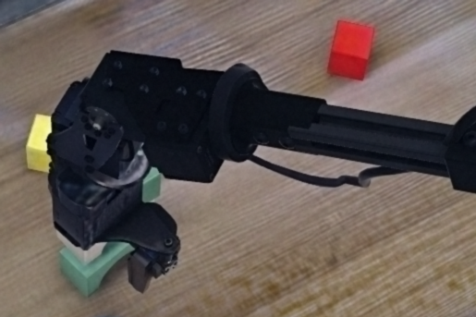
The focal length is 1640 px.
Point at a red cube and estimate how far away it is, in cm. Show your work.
Location: (354, 38)
Edges: (344, 77), (356, 24)
Span in pixels = √((356 − 344)² + (77 − 24)²) = 54 px
Physical span ≈ 4.1 cm
Depth = focal length × physical span ÷ span in pixels = 1640 × 4.1 ÷ 54 = 124.5 cm
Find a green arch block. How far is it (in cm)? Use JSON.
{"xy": [109, 254], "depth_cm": 112.3}
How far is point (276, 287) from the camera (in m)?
1.16
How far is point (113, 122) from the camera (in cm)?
86.7
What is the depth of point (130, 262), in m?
0.98
